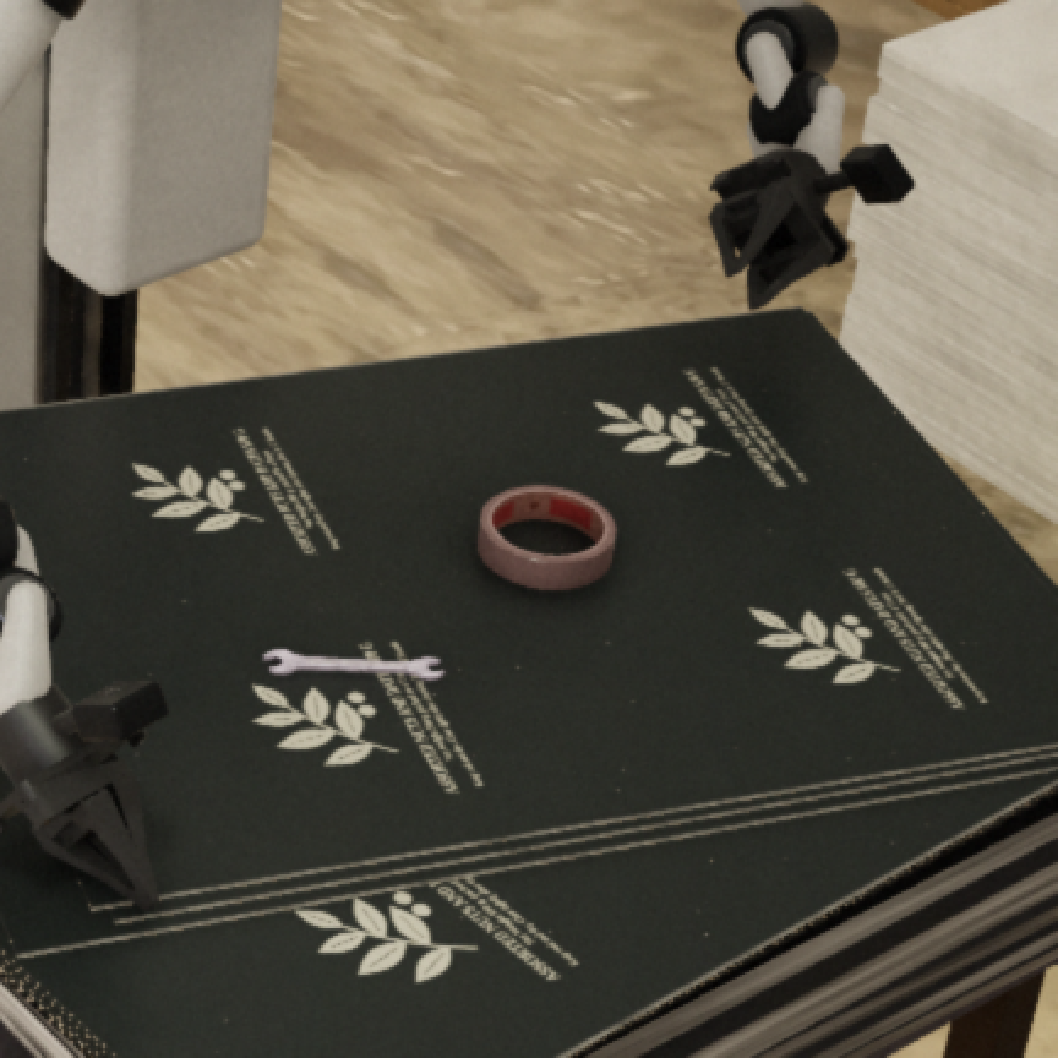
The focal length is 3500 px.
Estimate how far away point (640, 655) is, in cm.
237.5
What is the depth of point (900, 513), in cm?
253.0
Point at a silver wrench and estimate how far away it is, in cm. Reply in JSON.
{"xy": [356, 664], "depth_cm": 234.6}
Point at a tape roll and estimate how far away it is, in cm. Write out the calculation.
Position in the image: (549, 505)
Edge pixels: (480, 528), (614, 547)
Span in pixels = √((614 − 480)² + (547 − 528)²) = 135 px
Actual span ≈ 9.4 cm
Depth = focal length × actual span ÷ span in pixels = 3500 × 9.4 ÷ 135 = 243.7 cm
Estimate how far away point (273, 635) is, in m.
2.377
